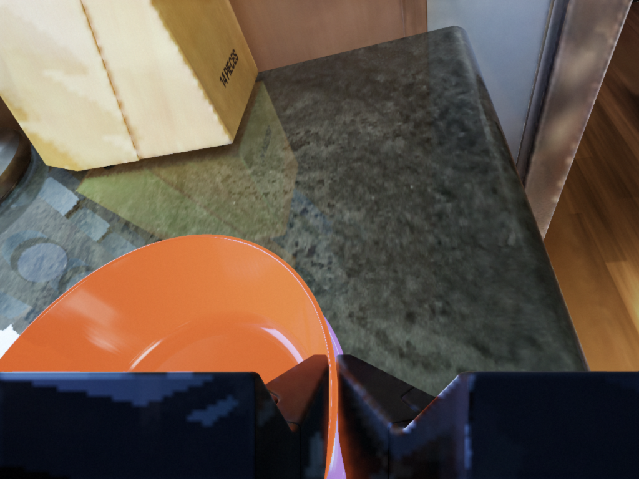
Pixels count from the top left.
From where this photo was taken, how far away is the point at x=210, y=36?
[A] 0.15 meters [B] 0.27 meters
[B]
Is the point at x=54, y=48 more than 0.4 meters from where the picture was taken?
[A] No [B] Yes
[A]
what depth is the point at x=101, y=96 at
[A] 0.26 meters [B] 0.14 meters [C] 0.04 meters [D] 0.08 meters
[A]
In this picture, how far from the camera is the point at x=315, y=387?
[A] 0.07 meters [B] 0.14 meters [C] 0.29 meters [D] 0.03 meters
[A]
